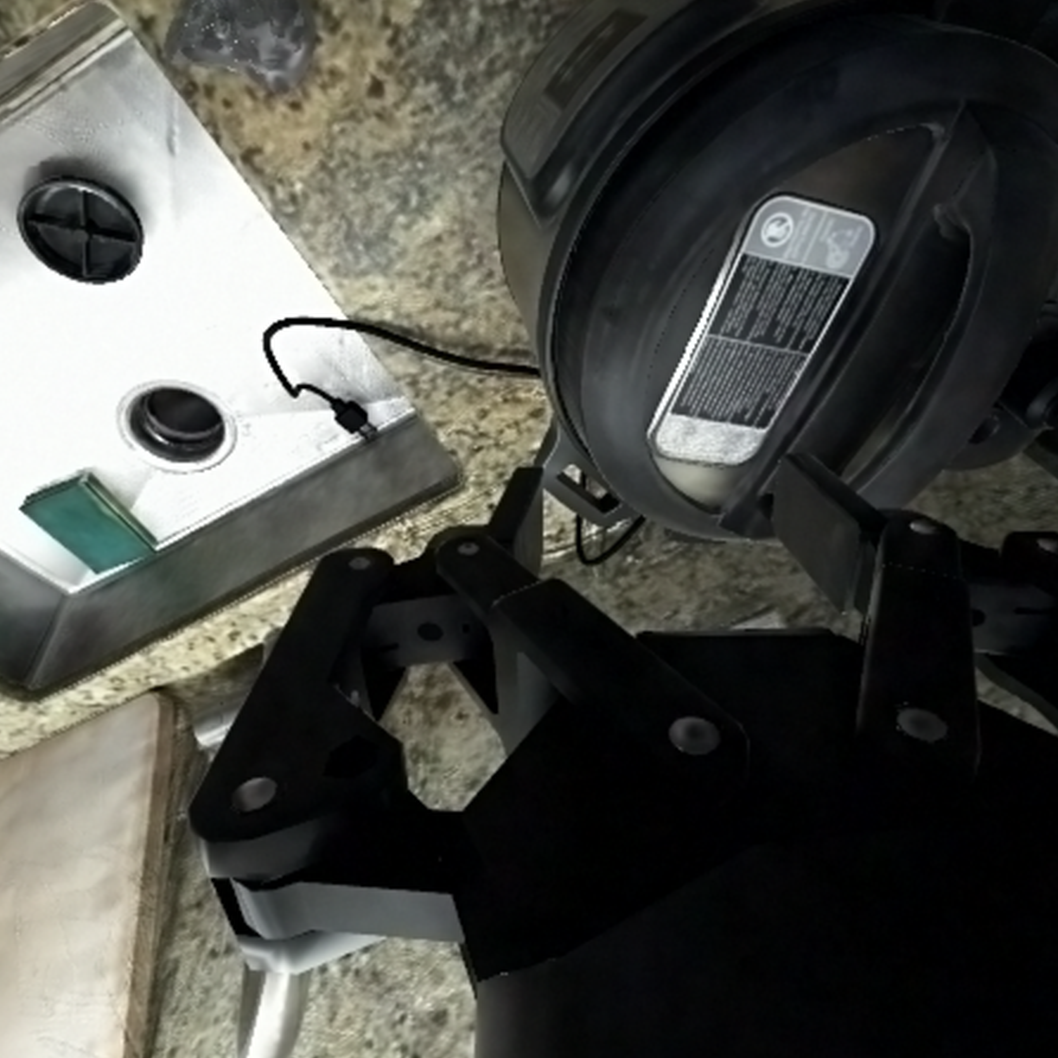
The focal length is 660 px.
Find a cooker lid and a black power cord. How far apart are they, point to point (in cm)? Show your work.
Cooker lid: at (859, 278), depth: about 23.8 cm
Black power cord: at (345, 418), depth: about 66.5 cm
Difference in the image plane: about 29.8 cm
Depth difference = 66.5 - 23.8 = 42.7 cm
Total distance = sqrt(difference in the image plane^2 + depth difference^2) = sqrt(29.8^2 + 42.7^2) = 52.1 cm
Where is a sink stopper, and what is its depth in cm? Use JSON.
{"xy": [55, 224], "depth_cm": 50.7}
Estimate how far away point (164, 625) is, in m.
0.64
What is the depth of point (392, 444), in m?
0.68
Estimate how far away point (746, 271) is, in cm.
23.2
